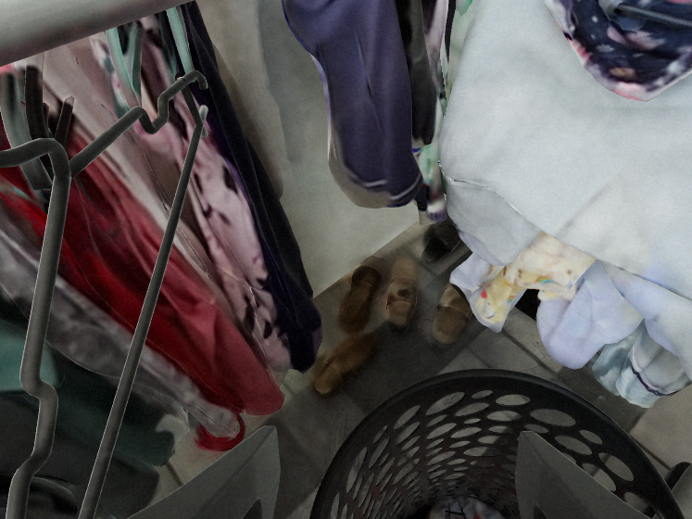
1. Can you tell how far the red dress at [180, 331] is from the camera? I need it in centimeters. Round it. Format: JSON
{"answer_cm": 55}
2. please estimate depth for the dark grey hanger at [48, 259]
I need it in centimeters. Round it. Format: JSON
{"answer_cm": 16}
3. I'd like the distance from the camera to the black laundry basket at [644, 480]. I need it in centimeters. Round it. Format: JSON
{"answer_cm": 56}
